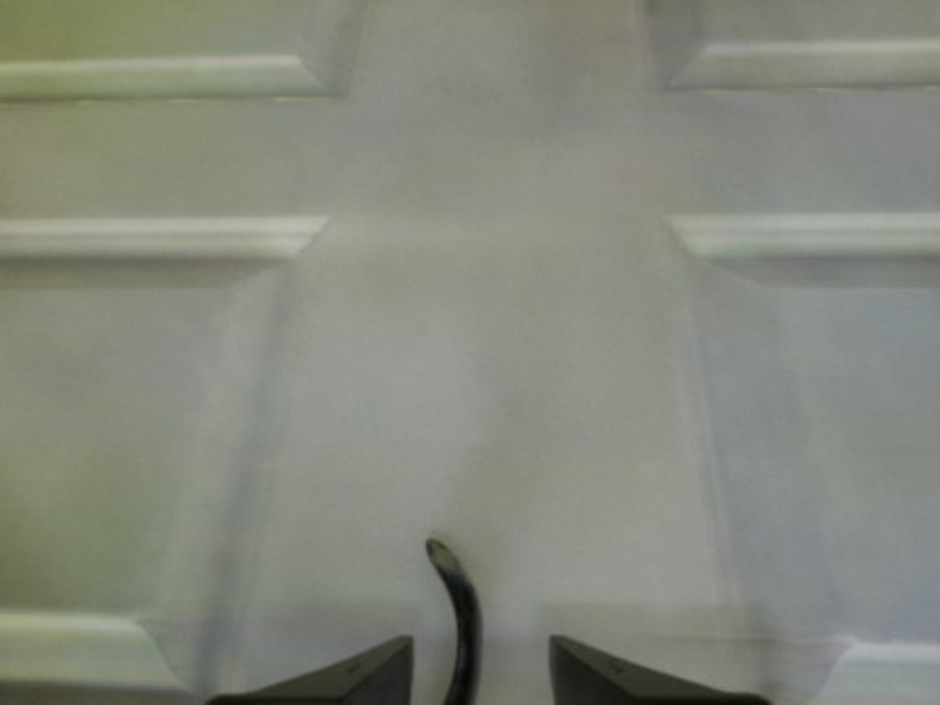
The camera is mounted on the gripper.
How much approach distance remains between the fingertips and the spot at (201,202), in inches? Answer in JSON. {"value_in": 7.4}
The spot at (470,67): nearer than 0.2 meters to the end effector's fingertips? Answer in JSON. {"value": false}
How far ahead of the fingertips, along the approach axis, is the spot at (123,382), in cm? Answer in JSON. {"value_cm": 11.9}
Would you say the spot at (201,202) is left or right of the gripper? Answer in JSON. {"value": "left"}
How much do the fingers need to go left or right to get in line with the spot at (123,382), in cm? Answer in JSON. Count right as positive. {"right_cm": -16.4}
